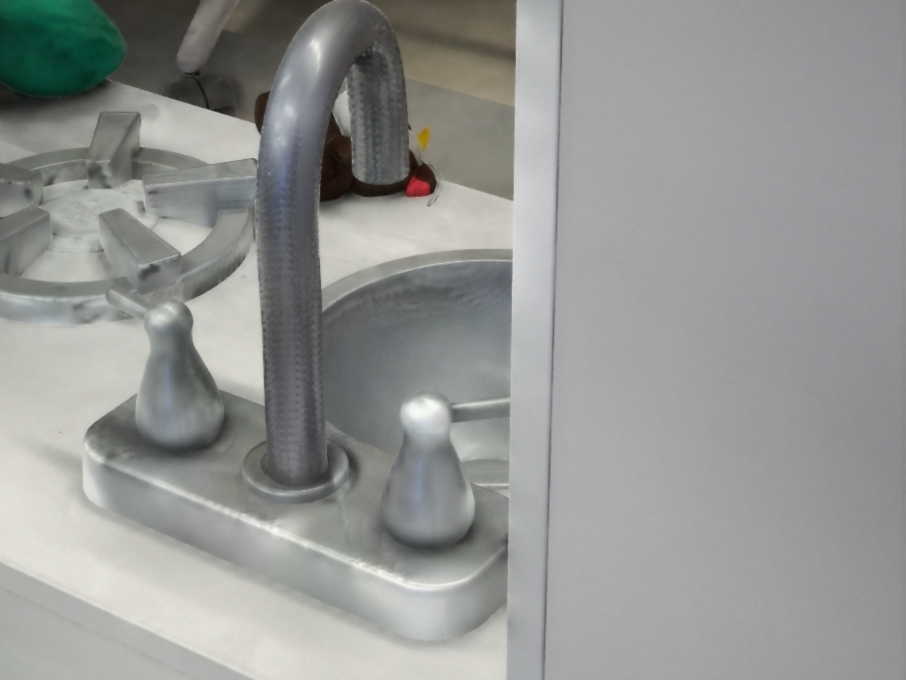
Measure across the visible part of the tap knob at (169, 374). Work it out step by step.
Actual span ≈ 5.1 cm
Endpoints: (152, 303), (188, 450)
Span in pixels = √((188 − 152)² + (450 − 303)²) = 151 px
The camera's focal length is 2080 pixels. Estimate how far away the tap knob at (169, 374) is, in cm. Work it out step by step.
Distance from the camera = focal length × actual span ÷ span in pixels = 2080 × 5.1 ÷ 151 = 70.3 cm
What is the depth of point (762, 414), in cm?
46.5
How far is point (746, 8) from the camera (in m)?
0.420
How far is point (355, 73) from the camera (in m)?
0.665
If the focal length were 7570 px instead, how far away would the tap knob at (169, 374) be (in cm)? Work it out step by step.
Distance from the camera = focal length × actual span ÷ span in pixels = 7570 × 5.1 ÷ 151 = 255.7 cm
